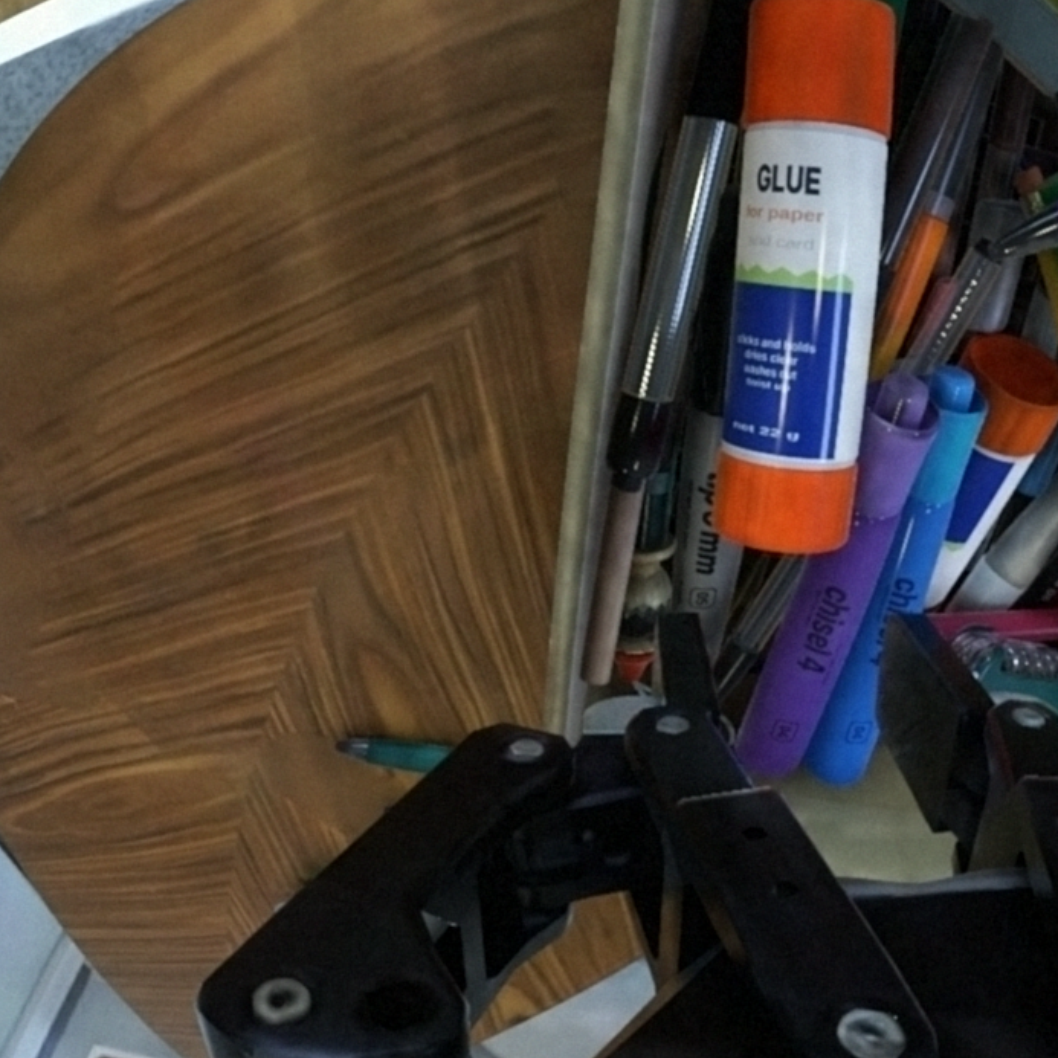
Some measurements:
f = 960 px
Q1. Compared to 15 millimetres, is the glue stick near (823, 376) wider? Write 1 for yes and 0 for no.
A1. 1

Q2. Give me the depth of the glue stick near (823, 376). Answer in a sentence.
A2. From the lens, the glue stick near (823, 376) is about 16 centimetres away.

